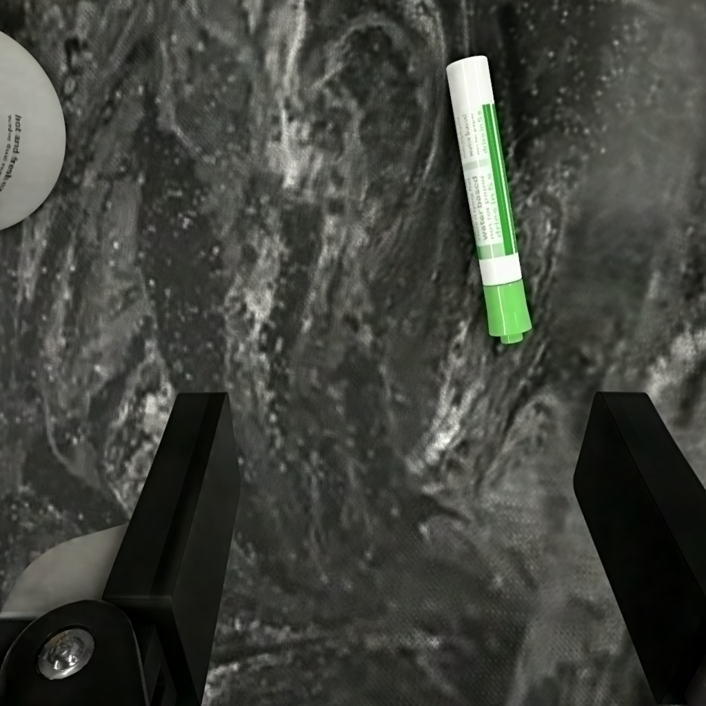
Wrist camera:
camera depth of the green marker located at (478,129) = 26 cm
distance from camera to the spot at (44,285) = 29 cm
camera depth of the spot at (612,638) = 33 cm
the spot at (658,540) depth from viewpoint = 8 cm
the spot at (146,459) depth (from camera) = 31 cm
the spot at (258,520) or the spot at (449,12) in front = the spot at (449,12)
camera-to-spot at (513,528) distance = 32 cm
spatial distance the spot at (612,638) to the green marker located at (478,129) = 26 cm
